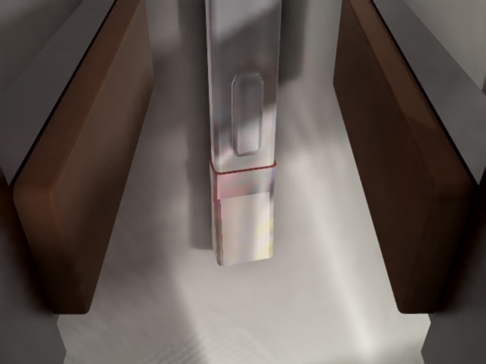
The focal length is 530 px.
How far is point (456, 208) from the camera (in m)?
0.040
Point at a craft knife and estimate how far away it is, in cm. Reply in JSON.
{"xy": [243, 67], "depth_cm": 9.0}
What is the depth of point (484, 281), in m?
0.038
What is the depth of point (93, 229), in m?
0.050
